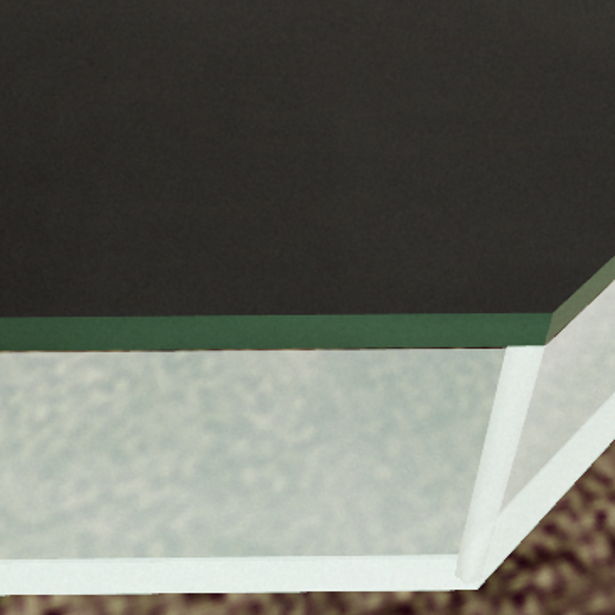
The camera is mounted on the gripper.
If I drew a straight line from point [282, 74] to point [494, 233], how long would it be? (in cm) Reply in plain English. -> 2.4 cm or so.
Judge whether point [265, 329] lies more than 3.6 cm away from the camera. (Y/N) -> Y.
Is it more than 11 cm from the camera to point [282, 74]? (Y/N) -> N.
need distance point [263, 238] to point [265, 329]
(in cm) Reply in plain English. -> Estimated: 0.7 cm.
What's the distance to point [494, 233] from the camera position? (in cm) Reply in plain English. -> Estimated at 6.7 cm.
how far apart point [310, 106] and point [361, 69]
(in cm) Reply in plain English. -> I get 0.7 cm.
